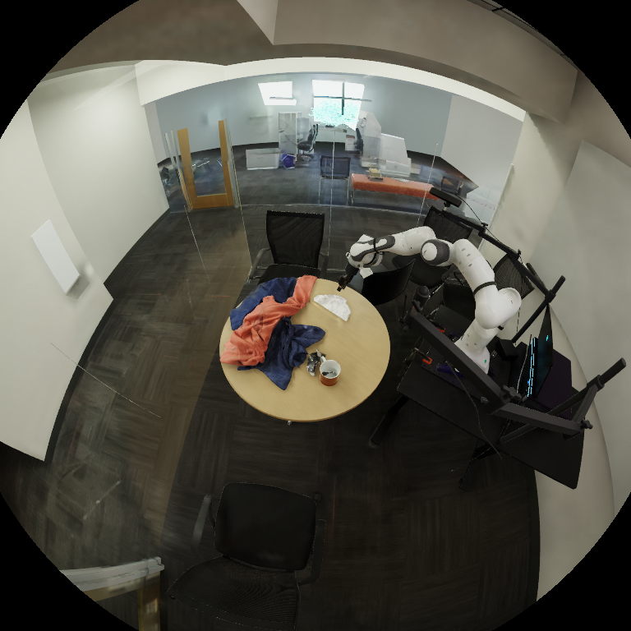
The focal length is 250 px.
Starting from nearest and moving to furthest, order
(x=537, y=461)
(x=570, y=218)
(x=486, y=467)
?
1. (x=537, y=461)
2. (x=570, y=218)
3. (x=486, y=467)

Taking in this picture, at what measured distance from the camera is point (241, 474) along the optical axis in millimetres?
1413

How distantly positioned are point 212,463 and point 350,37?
9.075 ft

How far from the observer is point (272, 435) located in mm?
1614

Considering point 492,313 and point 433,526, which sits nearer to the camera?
point 492,313

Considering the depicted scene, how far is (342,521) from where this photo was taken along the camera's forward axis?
122.0 cm

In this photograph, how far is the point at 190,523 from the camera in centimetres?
112.7

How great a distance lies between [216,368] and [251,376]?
968 mm

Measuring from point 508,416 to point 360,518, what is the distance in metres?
1.455

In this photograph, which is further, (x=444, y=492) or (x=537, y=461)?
(x=444, y=492)

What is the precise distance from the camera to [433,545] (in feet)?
3.391

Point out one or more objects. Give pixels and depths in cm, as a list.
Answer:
- red mug (330,380): 107.9 cm
- chair (287,235): 188.8 cm
- blue cloth (286,360): 117.1 cm
- orange scarf (263,324): 122.5 cm
- white scalloped paper placemat (334,305): 143.2 cm

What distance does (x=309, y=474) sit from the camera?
1437 millimetres

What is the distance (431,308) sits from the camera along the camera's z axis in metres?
2.401

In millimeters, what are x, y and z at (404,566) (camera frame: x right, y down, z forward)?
(585, 1648, 960)

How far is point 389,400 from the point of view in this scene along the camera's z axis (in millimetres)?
1787

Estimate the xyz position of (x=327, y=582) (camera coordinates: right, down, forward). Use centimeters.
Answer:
(7.5, 168.6, 92.2)

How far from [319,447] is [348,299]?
1028 mm
